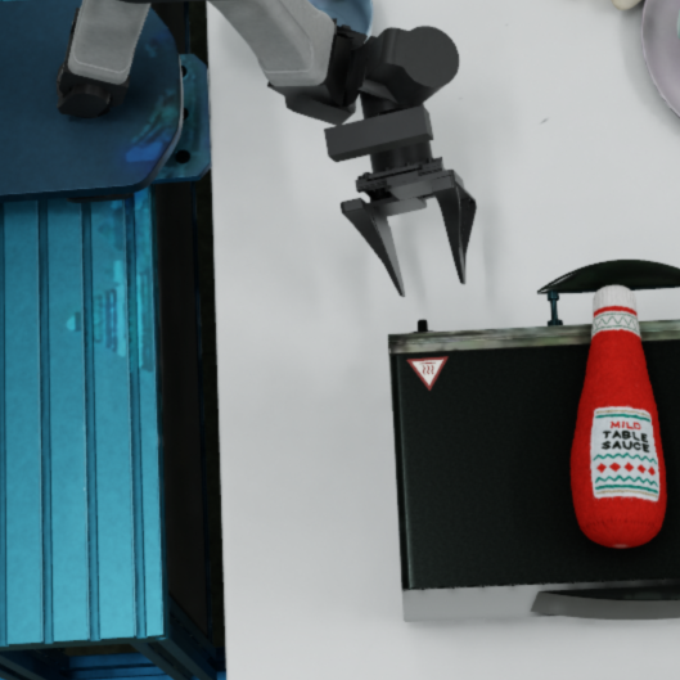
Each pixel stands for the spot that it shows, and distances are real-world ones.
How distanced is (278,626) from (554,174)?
53.3 centimetres

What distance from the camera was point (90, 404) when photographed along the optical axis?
5.769ft

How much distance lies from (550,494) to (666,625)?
0.253m

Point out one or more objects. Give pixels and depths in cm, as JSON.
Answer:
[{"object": "ketchup bottle", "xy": [606, 473], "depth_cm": 141.7}]

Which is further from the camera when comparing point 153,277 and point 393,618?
point 153,277

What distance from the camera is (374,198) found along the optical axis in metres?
1.657

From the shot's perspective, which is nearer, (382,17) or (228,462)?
(228,462)

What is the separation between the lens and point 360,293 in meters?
1.768

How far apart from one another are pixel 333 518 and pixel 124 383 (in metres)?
0.250

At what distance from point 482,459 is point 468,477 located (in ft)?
0.065

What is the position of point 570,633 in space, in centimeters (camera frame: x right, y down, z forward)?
(21.6, 27.5, 166.0)

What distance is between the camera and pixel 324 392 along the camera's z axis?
1.739 metres

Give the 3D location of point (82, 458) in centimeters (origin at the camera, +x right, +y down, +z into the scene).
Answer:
(-25.3, 11.6, 173.0)

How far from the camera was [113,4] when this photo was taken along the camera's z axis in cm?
150.2

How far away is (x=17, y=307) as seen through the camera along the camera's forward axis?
1779 millimetres

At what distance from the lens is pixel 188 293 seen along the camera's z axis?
2121 mm

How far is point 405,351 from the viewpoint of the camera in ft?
5.023

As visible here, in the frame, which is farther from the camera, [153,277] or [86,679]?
[86,679]
